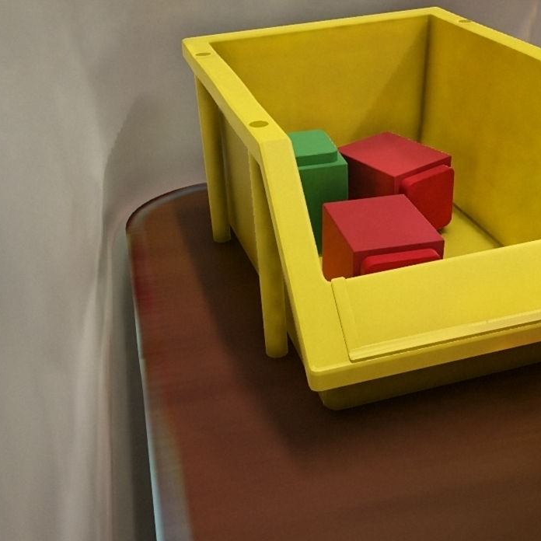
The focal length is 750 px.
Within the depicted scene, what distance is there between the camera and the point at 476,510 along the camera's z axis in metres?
0.190

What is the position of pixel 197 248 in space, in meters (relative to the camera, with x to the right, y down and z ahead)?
(-0.031, -0.009, 0.320)

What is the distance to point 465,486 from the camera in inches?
7.75

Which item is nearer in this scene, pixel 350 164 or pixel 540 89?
pixel 540 89

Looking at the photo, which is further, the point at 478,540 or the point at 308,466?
the point at 308,466

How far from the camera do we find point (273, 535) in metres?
0.188

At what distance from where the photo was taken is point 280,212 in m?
0.199

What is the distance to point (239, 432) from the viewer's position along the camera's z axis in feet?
0.723

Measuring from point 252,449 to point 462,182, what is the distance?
164 millimetres

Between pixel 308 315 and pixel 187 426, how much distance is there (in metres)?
0.057

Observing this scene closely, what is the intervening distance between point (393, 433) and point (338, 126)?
0.548 feet

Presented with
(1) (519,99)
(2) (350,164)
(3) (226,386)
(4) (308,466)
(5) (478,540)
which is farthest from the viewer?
(2) (350,164)

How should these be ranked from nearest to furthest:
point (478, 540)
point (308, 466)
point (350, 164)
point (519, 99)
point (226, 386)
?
point (478, 540), point (308, 466), point (226, 386), point (519, 99), point (350, 164)

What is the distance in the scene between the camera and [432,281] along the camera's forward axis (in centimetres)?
20.2

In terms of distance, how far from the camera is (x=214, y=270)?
303 millimetres

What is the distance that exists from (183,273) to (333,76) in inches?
4.30

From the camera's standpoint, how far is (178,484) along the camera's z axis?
0.204m

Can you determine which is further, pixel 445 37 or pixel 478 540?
pixel 445 37

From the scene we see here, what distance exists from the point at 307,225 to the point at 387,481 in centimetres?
7.1

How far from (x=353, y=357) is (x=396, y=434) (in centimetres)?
3.7

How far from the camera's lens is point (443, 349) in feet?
0.651

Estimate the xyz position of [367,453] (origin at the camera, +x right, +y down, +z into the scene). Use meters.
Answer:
(0.027, 0.051, 0.210)

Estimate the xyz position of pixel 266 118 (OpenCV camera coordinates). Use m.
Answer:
(-0.001, -0.044, 0.217)
